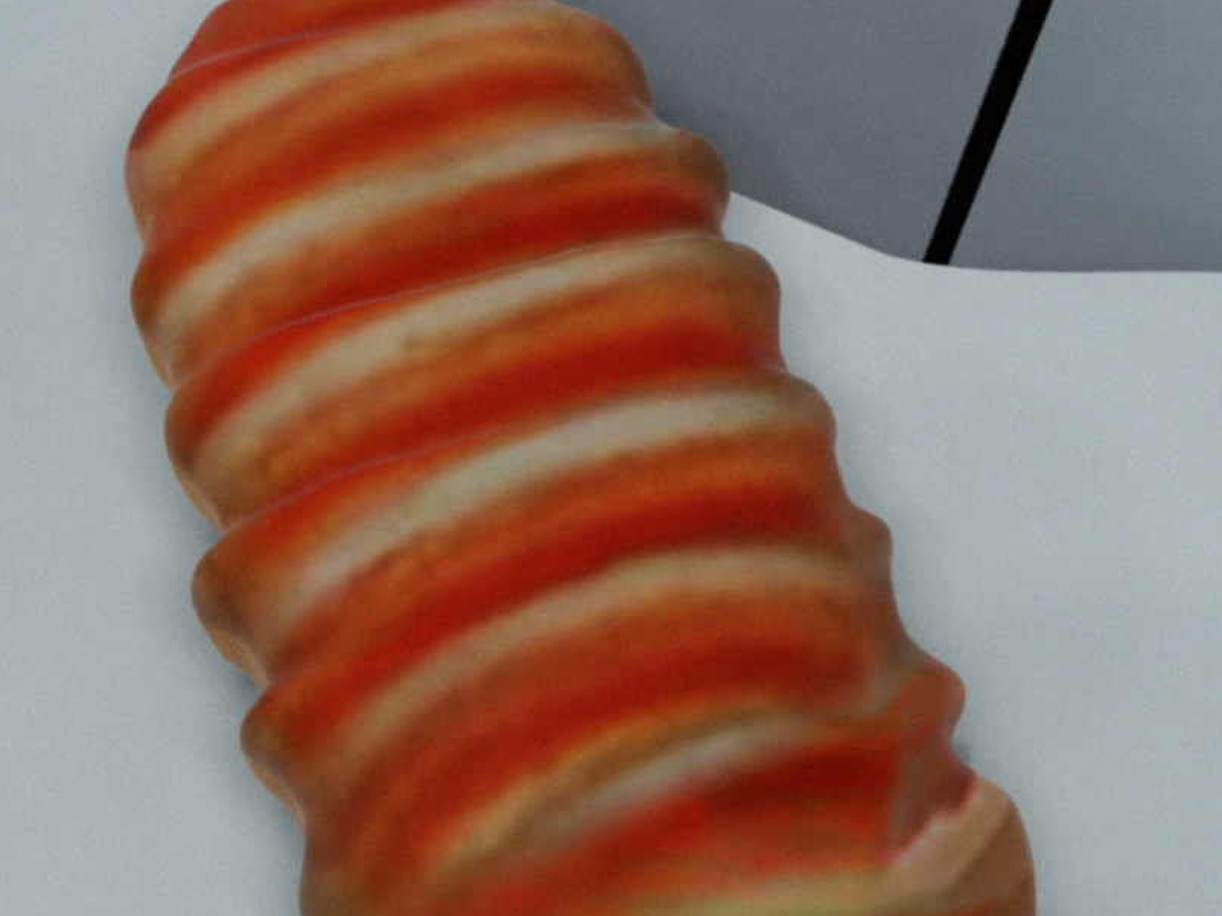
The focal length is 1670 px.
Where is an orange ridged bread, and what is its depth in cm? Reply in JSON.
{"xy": [738, 906], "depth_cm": 13.7}
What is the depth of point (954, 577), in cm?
19.6
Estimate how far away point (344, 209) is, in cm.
16.8
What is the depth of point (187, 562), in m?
0.185
